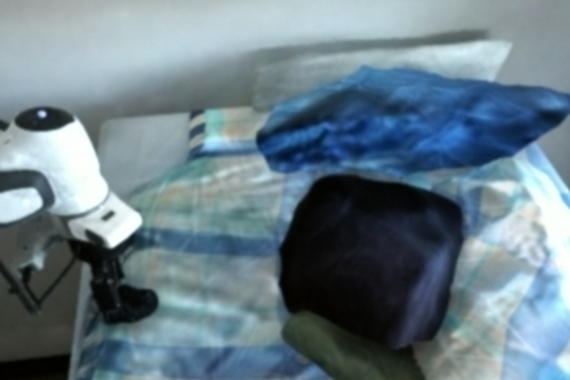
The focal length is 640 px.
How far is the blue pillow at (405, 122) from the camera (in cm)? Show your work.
Actual span ≈ 62.5 cm
Edges: (268, 117), (555, 128)
Apparent span = √((555 − 268)² + (128 − 117)²) = 287 px
Distance = focal length × actual span / apparent span = 640 × 62.5 / 287 = 139.4 cm
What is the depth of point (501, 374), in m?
0.92
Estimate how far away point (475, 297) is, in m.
1.02
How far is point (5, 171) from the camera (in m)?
0.81
